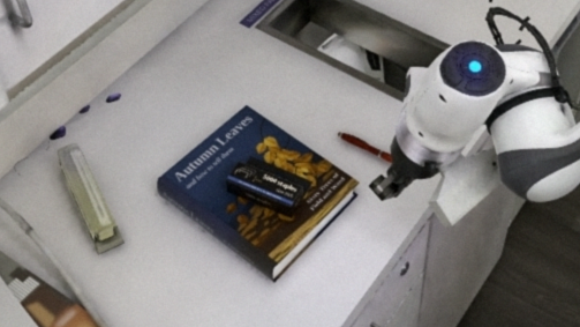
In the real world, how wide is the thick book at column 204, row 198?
about 0.24 meters
